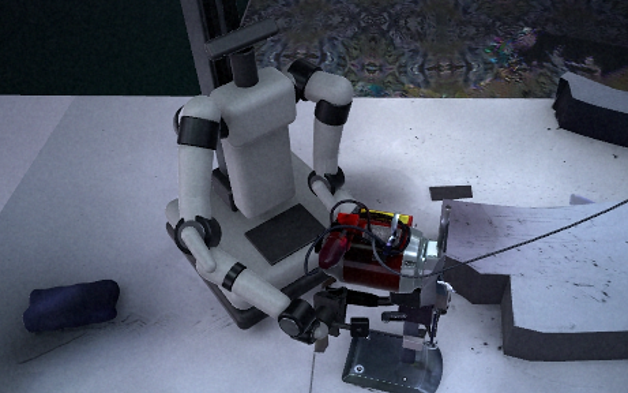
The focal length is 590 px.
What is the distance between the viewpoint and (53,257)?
194.9 cm

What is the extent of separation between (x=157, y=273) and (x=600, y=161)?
159.0 cm

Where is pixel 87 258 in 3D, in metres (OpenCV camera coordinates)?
(-0.745, 0.204, 1.936)

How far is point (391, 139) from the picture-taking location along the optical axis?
2279mm

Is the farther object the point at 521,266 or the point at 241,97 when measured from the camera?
the point at 521,266

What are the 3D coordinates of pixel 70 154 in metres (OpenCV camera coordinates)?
(-0.965, -0.164, 2.331)

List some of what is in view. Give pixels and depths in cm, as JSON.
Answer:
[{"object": "long curved block", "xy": [623, 111], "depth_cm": 209.5}]

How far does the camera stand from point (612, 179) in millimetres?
2054

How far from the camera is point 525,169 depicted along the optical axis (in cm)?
211.4

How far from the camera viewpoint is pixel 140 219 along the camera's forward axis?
80.80 inches

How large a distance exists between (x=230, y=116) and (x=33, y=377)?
94.3 cm

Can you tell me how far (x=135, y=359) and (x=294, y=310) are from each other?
0.679m

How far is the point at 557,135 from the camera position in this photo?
2237mm

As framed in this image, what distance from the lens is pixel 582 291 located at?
1.560 metres

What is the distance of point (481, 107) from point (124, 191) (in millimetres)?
1434

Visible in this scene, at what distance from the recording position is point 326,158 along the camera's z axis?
1562 millimetres

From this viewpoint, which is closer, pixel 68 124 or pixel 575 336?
pixel 575 336

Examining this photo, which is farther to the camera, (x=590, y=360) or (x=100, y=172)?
(x=100, y=172)
